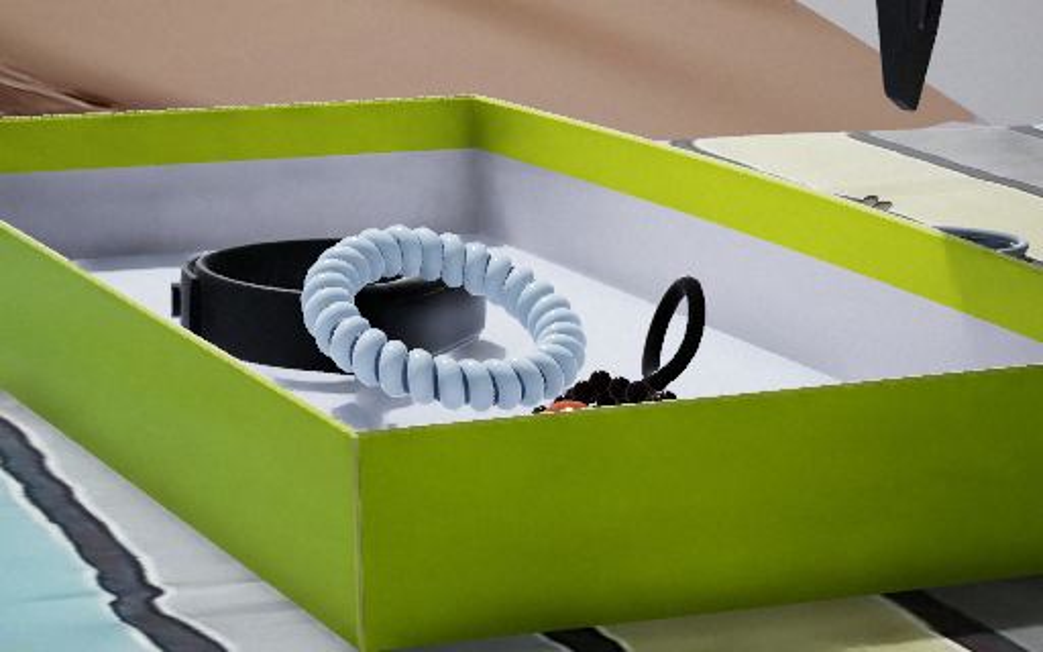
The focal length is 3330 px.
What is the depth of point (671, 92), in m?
1.406
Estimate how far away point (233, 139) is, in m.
0.743
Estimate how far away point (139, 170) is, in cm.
73.4
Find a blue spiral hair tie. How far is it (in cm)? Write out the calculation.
Pixel: (526, 382)
Edge pixels: (303, 291), (584, 351)
Size in the image = sqrt((584 - 303)^2 + (351 - 291)^2) = 287 px
Real size ≈ 5.2 cm
Depth = focal length * real size / size in the image = 3330 * 5.2 / 287 = 60.3 cm
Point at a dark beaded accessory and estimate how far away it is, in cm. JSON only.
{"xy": [587, 398], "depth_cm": 55.2}
